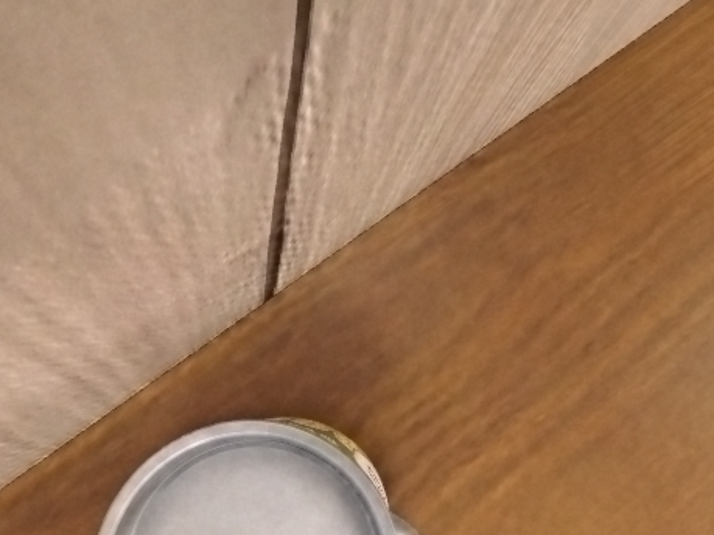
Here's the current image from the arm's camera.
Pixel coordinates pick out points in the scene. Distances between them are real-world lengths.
The segment joining pixel (523, 56) and pixel (3, 97) has a length of 121 millimetres.
The segment joining pixel (245, 17) and pixel (562, 308) has a length of 141 millimetres.
The segment joining pixel (154, 170) and pixel (220, 419) has a length of 109 millimetres.
Measured from the camera, pixel (154, 170) is 87 millimetres away.
